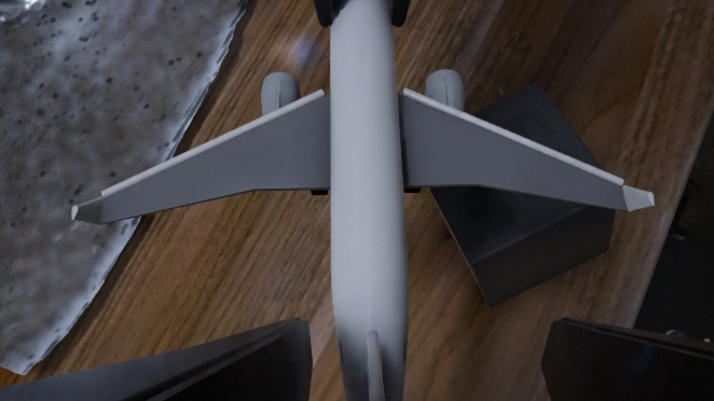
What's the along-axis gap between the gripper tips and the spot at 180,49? The gripper's remaining advance to be level with the spot at 180,49 is 283 mm.
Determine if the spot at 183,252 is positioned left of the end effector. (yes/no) Yes
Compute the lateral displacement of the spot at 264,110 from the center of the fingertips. The side offset from the fingertips to the spot at 264,110 works out to 35 mm left.
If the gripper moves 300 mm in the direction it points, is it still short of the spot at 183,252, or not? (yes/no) No
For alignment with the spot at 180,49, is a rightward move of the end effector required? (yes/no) No
